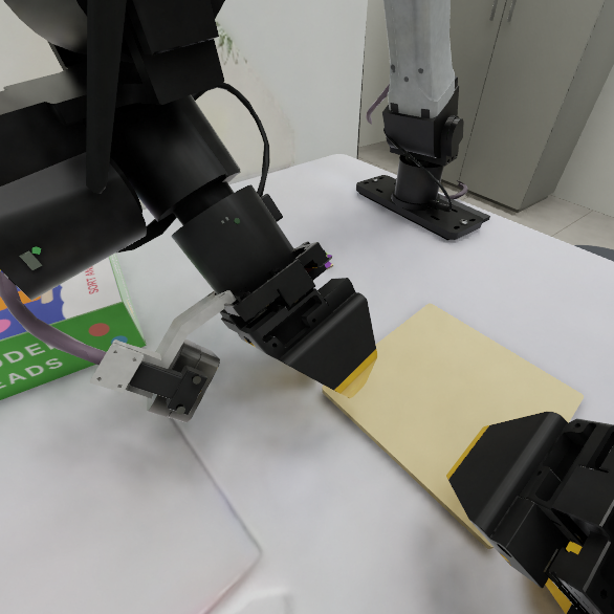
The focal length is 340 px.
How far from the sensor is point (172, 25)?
0.133 m

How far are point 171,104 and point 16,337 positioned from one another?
20.7 centimetres

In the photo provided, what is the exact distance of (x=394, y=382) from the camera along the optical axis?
26.9 centimetres

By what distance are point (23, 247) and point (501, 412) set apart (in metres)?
0.295

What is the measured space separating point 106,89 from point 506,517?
0.708ft

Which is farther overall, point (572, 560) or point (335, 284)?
point (335, 284)

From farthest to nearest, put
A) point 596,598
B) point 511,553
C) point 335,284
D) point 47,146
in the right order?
point 335,284 > point 47,146 > point 511,553 > point 596,598

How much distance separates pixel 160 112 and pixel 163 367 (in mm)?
126

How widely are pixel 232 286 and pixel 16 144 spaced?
0.336ft

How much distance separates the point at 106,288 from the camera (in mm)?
302

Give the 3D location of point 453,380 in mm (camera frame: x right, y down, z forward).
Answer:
(121, 61, 267)

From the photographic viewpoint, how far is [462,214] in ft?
1.516

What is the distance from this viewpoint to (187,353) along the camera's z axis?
0.654ft

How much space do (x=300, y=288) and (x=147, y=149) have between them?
10.0cm

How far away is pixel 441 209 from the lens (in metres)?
0.452

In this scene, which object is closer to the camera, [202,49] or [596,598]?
[596,598]

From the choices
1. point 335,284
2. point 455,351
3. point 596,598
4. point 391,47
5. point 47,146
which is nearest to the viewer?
point 596,598

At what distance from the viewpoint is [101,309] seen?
0.283 meters

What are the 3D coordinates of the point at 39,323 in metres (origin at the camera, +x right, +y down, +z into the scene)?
(-0.135, 0.009, 0.189)

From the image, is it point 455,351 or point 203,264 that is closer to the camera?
point 203,264

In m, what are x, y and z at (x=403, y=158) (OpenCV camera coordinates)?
(0.138, -0.204, 0.464)

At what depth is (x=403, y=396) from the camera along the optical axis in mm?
259

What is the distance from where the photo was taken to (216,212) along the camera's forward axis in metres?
0.186
